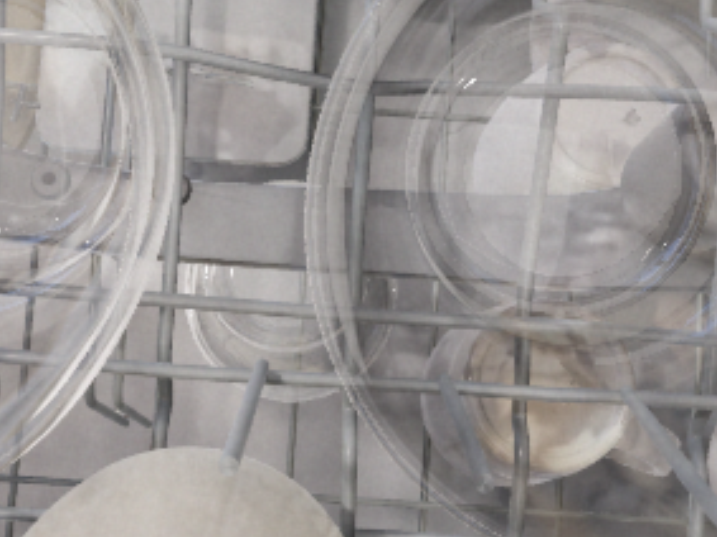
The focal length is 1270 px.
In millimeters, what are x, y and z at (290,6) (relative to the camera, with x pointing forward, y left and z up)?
(586, 31, 120)

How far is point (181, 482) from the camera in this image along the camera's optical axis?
0.686 ft

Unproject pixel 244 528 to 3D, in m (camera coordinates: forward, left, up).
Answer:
(0.196, 0.018, -0.040)

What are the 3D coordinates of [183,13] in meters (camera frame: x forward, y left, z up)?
(0.258, 0.035, 0.051)

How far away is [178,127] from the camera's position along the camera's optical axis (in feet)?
0.860

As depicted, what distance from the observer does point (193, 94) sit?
1.898ft

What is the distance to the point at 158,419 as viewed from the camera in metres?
0.269

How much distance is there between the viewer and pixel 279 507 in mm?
211

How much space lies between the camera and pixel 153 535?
0.613 feet

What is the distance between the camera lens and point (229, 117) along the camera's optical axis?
22.74 inches

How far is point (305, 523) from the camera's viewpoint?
0.696ft

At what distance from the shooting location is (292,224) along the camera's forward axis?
331 millimetres
